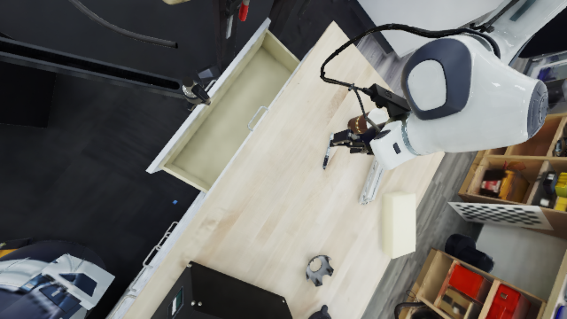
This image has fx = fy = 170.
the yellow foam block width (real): 14 cm
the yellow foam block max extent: 27 cm
